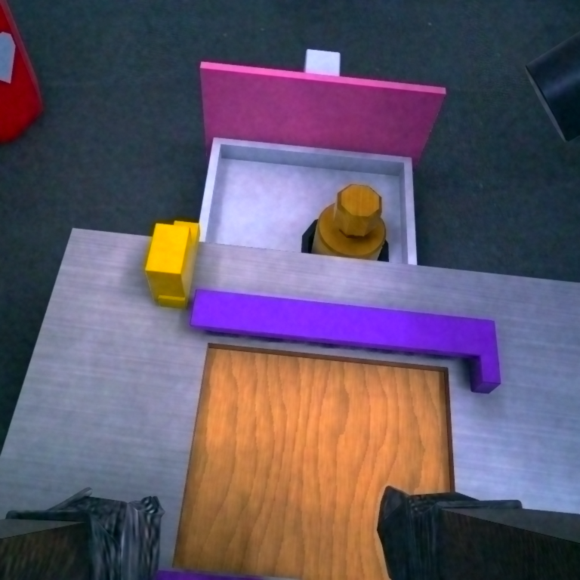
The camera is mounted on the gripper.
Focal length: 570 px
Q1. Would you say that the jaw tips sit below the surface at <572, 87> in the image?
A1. Yes.

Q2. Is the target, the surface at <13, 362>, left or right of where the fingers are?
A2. Left.

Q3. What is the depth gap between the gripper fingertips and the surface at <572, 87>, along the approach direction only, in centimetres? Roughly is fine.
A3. 1 centimetre.

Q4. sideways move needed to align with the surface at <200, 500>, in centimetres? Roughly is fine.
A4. 2 centimetres to the left.

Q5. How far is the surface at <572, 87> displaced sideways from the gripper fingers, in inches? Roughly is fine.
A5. 2 inches to the right.

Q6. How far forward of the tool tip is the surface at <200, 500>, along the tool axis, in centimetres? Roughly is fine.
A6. 4 centimetres.

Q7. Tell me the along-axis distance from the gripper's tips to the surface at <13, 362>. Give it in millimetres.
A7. 154 millimetres.

